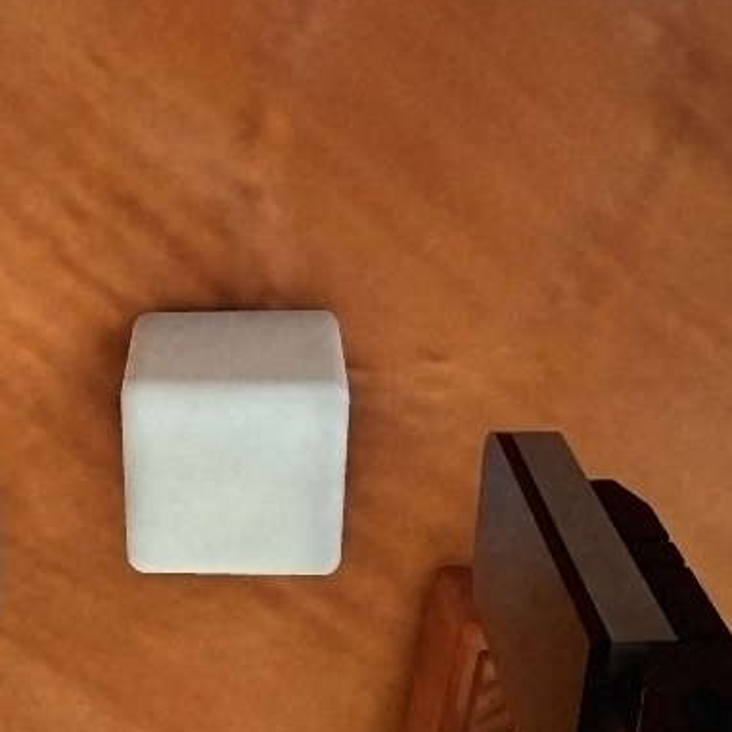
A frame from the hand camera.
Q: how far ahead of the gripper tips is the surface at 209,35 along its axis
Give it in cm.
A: 3.1 centimetres from the fingertips.
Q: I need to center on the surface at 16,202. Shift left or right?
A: Left, as far as I can tell.
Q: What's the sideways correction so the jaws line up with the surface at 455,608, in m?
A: Probably 0.029 metres right.
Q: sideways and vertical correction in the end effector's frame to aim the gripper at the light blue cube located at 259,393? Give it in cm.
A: The gripper should go 0.2 centimetres right and 1.1 centimetres up.
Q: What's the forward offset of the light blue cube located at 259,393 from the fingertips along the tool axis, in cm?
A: Approx. 0.9 centimetres.
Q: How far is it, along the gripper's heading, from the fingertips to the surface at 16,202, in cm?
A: About 3.2 centimetres along the axis.
